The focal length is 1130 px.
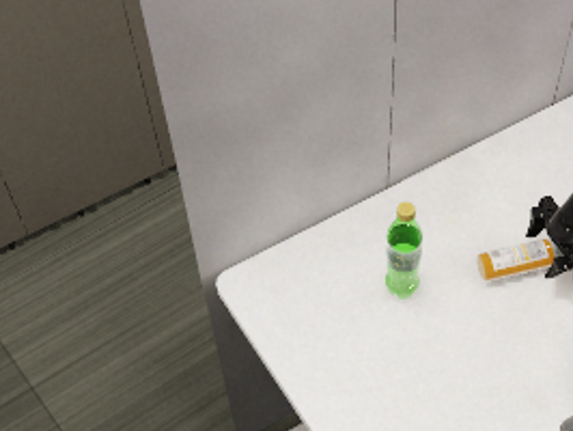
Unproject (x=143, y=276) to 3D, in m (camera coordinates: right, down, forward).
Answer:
(-0.372, 0.162, 3.003)

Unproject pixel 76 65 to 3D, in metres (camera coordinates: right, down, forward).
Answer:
(-0.485, -0.346, 2.734)

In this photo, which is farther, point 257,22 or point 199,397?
point 199,397

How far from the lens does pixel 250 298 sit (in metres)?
2.068

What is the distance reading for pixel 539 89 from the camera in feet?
7.327

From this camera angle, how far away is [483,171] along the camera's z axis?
2.208 meters

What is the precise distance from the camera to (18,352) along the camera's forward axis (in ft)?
9.491

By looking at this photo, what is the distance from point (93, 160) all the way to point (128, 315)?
411mm

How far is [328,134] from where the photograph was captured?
1.976 m

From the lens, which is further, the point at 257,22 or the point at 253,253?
the point at 253,253

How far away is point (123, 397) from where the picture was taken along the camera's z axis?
2.799m

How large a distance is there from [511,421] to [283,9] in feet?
2.571

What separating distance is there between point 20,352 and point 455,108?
1359 mm

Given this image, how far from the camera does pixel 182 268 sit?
3012 millimetres

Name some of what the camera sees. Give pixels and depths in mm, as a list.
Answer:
- green soda bottle (401, 263): 1943 mm

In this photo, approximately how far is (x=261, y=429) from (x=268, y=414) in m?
0.090

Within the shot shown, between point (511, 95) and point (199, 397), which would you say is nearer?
point (511, 95)

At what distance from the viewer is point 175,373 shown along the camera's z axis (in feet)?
9.280
